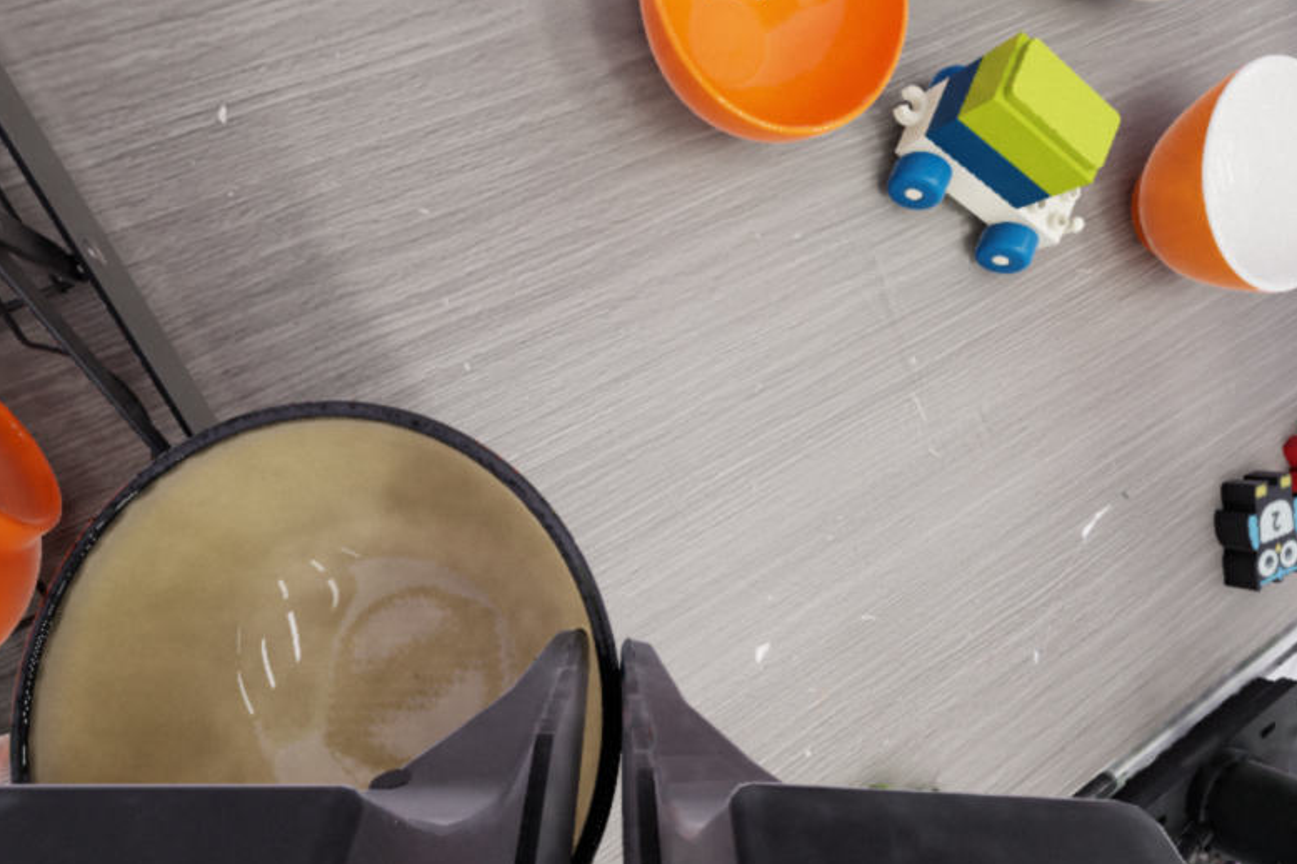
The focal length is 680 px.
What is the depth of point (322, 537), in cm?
18.2
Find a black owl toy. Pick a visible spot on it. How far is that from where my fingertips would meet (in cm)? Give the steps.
Where the fingertips would meet: at (601, 627), depth: about 14.1 cm
Black owl toy: at (1252, 549), depth: about 42.8 cm
Forward = object depth - fingertip depth = 42.8 - 14.1 = 28.7 cm
Right of the fingertips: about 40.6 cm
Down from the fingertips: about 1.0 cm
Straight-line distance = sqrt(forward^2 + right^2 + down^2) = sqrt(28.7^2 + 40.6^2 + 1.0^2) = 49.7 cm
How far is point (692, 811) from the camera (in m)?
0.064
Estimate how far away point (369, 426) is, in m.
0.144
